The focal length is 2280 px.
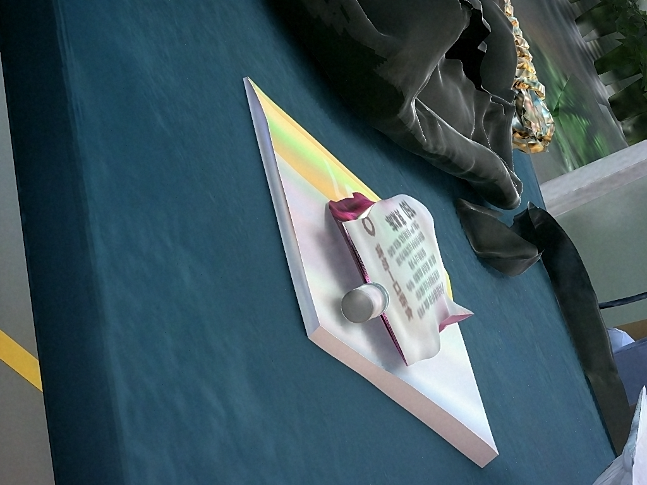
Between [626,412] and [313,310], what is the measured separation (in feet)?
1.754

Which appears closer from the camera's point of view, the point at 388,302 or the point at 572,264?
the point at 388,302

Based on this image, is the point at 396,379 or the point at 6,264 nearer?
the point at 396,379

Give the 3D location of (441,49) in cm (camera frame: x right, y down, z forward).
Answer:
(6.5, -10.7, 126.5)

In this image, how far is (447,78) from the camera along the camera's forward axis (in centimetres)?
145.1

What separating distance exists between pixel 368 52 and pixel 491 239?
0.232m

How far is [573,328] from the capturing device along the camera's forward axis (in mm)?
1568

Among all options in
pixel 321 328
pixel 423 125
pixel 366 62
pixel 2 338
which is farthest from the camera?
pixel 2 338

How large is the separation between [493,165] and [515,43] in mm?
233

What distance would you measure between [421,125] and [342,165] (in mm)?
116

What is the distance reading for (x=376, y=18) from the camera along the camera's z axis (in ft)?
4.091

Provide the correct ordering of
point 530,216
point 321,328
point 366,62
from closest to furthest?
1. point 321,328
2. point 366,62
3. point 530,216

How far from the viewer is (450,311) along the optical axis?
3.929 feet

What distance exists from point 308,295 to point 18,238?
5.361 ft

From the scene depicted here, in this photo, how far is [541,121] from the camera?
1.618 m

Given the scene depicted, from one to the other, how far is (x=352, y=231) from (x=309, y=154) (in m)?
0.069

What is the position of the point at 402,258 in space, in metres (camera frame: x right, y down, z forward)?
(0.040, 0.008, 1.147)

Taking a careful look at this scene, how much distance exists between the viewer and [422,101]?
1.417 metres

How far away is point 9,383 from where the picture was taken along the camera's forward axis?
97.93 inches

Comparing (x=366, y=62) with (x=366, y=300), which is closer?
(x=366, y=300)

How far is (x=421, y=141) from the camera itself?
132.4 centimetres

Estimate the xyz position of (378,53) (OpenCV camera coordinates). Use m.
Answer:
(0.030, -0.102, 1.237)

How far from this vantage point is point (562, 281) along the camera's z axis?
5.183 feet
